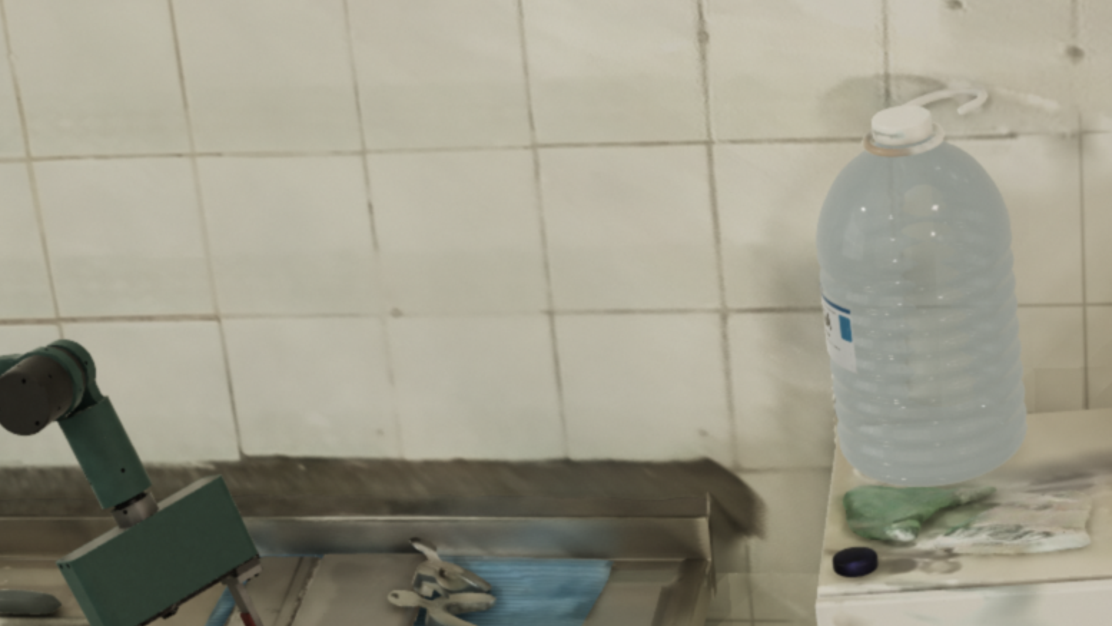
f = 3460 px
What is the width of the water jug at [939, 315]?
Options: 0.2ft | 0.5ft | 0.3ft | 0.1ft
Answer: 0.5ft
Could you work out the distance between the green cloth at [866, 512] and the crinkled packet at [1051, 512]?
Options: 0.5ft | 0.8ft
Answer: 0.5ft
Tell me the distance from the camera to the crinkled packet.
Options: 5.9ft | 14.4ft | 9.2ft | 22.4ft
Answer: 9.2ft
